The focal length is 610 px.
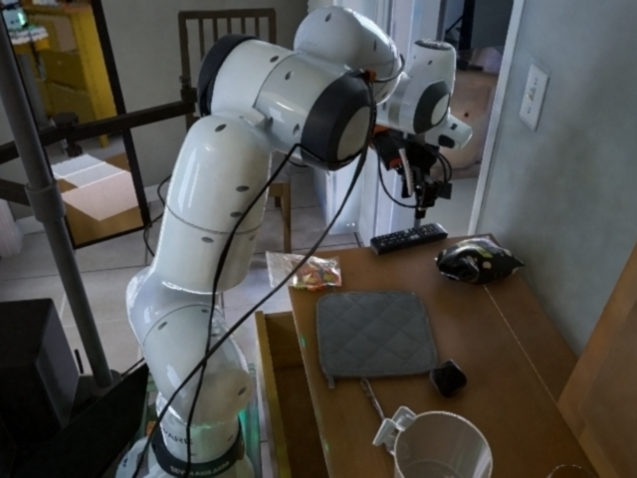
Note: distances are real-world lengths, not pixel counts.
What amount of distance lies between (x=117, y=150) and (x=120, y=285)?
1.898ft

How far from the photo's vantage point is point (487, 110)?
2.962 meters

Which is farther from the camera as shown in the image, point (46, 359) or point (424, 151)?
point (424, 151)

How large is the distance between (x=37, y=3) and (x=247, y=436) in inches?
74.37

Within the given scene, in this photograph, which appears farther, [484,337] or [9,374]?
[484,337]

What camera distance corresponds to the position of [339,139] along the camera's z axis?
63.8cm

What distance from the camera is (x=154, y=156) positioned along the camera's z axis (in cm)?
288.8

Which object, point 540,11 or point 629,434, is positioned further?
point 540,11

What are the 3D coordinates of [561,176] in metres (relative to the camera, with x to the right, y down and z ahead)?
(0.443, -0.113, 1.108)

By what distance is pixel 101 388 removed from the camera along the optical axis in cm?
112.5

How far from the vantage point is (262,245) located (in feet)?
8.991

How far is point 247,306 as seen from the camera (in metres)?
2.437

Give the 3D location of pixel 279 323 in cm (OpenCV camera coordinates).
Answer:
(-8.3, 17.6, 127.4)

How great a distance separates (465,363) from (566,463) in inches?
8.94

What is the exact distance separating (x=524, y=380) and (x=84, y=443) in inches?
28.34

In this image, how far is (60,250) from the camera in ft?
3.031

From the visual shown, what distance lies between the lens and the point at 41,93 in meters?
2.359
